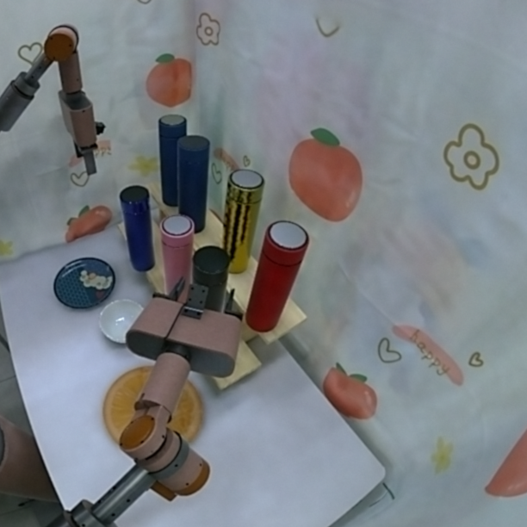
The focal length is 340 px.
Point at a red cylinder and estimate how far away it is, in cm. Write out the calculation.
Position in the image: (285, 236)
Endpoints: (264, 236), (306, 250)
Size in the image = √((306 - 264)² + (250 - 236)²) = 44 px
Real size ≈ 6.1 cm
Depth = focal length · real size / size in the image = 340 · 6.1 / 44 = 47.1 cm
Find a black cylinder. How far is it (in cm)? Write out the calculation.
Position in the image: (210, 264)
Endpoints: (211, 245), (211, 285)
Size in the image = 285 - 245 = 40 px
Real size ≈ 7.0 cm
Depth = focal length · real size / size in the image = 340 · 7.0 / 40 = 59.5 cm
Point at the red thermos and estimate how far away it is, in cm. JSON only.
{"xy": [282, 279], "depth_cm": 49.0}
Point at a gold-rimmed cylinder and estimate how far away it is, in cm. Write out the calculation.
Position in the image: (242, 180)
Endpoints: (227, 186), (264, 186)
Size in the image = 264 - 227 = 37 px
Real size ≈ 6.1 cm
Depth = focal length · real size / size in the image = 340 · 6.1 / 37 = 56.1 cm
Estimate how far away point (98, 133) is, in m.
0.698
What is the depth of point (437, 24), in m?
0.284
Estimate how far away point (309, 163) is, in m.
0.561
